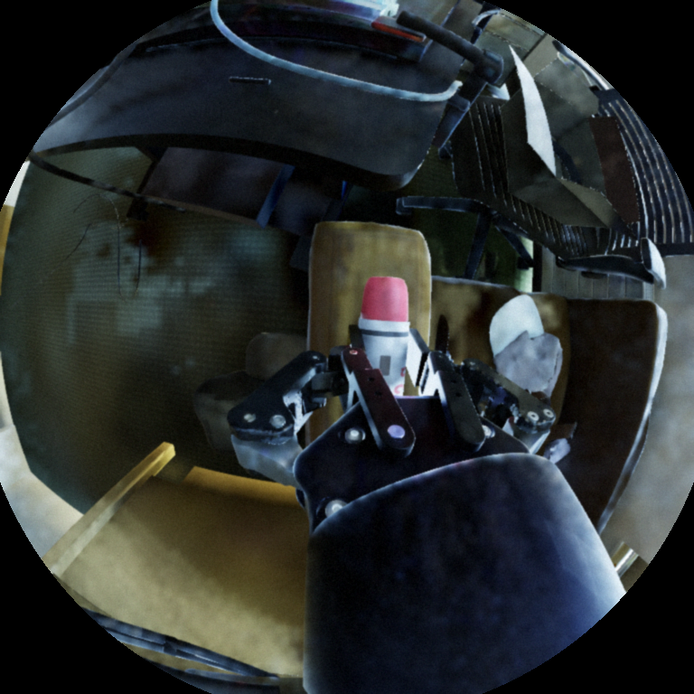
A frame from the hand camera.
the grey white cloth at (516, 354) camera range = 0.417 meters
the black office chair at (501, 212) depth (from camera) = 0.415 meters
the cardboard box at (554, 192) or the point at (380, 309) nearer camera = the point at (380, 309)
the point at (370, 96) z distance from camera = 0.122 meters
sensor-to-point at (157, 370) distance = 0.867 meters
camera depth of the point at (182, 472) = 0.937 meters
range the black office chair at (501, 212) to the cardboard box at (554, 192) = 0.130 meters
the point at (298, 145) depth (from camera) = 0.127 meters
